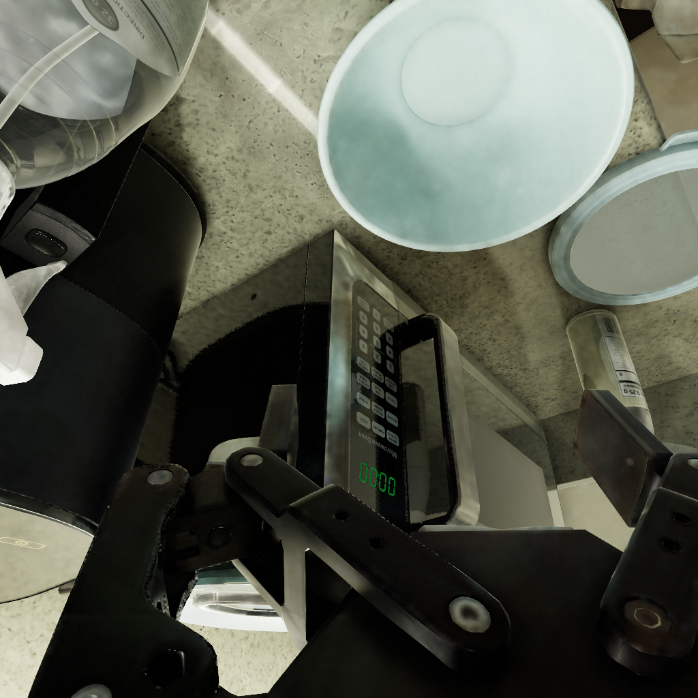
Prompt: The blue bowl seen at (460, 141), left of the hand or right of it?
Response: right

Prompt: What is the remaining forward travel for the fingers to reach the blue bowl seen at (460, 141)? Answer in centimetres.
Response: 27.4

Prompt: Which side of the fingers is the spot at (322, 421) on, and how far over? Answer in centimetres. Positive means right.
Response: -4.2

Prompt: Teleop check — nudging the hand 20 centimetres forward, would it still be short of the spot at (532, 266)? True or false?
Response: true

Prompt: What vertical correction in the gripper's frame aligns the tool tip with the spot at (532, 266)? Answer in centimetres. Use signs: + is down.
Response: 4.5

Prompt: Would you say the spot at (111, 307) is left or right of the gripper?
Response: left

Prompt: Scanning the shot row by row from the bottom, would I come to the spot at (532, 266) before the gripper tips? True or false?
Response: false

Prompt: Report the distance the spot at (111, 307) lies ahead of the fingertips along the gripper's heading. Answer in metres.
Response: 0.170

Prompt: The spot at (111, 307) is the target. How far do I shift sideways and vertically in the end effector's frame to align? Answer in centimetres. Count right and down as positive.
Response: -17.4, 2.3

